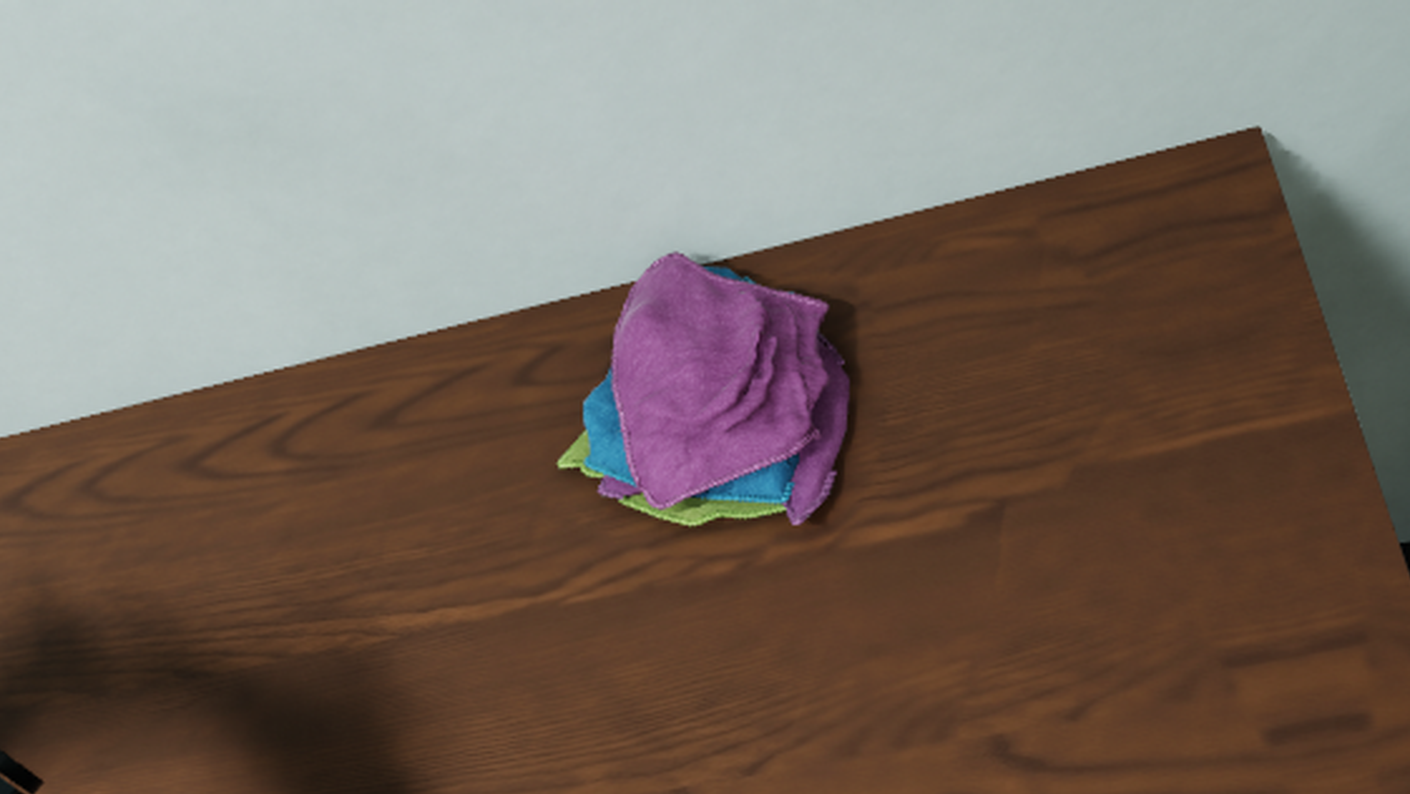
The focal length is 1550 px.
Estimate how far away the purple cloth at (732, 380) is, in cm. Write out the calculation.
Physical size ~ 17.9 cm
Edges: (611, 380), (828, 380)
Apparent size = 828 - 611 = 217 px
Distance from the camera = focal length * physical size / apparent size = 1550 * 17.9 / 217 = 127.9 cm
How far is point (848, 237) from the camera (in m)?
1.36
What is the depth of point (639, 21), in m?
1.20
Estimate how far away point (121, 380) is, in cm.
150.1
